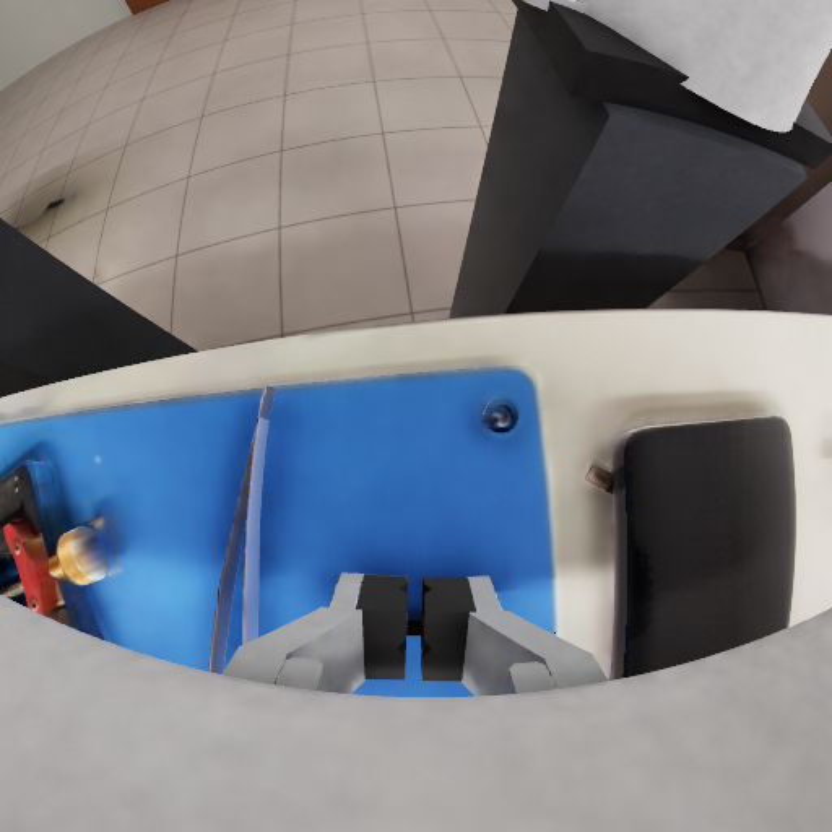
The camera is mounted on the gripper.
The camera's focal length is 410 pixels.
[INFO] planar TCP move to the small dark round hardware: Right by 0.022 metres / up by 0.042 metres.
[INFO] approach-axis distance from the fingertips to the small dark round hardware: 0.010 metres.
